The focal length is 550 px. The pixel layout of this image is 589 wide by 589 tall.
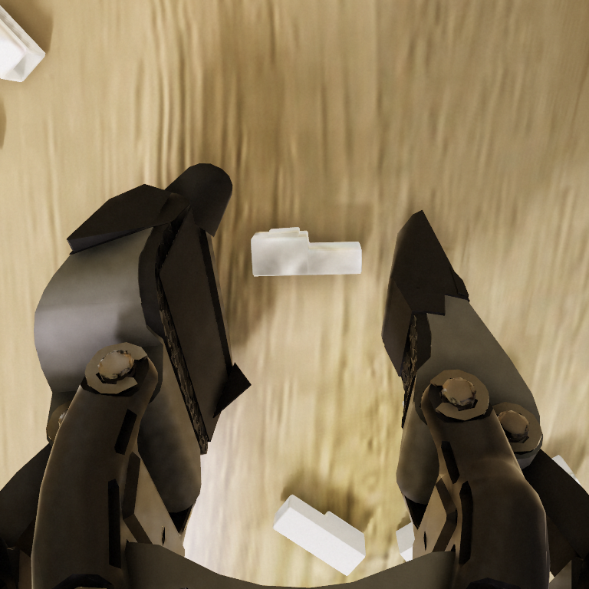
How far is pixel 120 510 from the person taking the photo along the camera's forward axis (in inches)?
2.64

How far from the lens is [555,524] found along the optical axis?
8.1 cm

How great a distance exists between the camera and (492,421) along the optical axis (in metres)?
0.08

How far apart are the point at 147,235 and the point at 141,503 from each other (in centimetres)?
4.1

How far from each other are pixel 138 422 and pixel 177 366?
0.069 ft

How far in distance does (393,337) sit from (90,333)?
62 millimetres

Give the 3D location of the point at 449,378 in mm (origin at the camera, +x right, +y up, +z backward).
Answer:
(24, -13, -84)

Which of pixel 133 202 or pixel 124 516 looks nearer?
pixel 124 516

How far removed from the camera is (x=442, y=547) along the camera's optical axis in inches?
2.93

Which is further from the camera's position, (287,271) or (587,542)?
(287,271)

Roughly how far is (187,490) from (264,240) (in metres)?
0.06

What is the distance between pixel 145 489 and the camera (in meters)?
0.08

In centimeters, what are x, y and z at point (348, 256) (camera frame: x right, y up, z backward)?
(1.3, 0.9, -12.7)

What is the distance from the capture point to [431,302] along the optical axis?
10.4 centimetres

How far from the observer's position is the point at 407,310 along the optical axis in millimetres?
105

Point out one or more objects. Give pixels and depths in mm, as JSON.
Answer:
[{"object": "white plastic connector", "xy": [345, 541], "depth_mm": 150}]

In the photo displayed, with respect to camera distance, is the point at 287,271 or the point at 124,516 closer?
the point at 124,516

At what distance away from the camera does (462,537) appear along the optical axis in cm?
6.4
